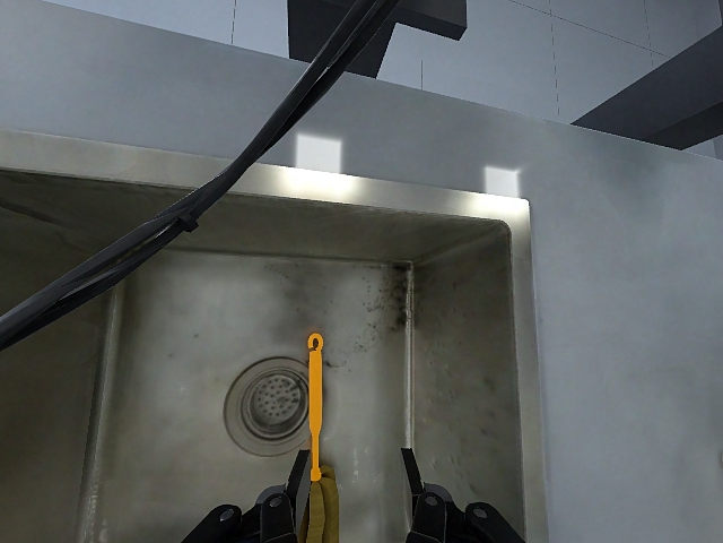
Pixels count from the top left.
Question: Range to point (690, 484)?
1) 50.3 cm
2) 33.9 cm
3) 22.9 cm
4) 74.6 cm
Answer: 3

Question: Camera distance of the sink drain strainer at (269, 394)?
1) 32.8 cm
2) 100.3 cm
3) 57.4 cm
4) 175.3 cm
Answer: 1

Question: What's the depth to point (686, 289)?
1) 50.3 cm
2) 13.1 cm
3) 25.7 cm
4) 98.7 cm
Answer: 3

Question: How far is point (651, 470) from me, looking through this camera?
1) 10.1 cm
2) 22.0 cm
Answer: 2

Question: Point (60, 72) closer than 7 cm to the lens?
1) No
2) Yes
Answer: 1

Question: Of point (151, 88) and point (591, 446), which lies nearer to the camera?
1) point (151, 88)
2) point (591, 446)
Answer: 1

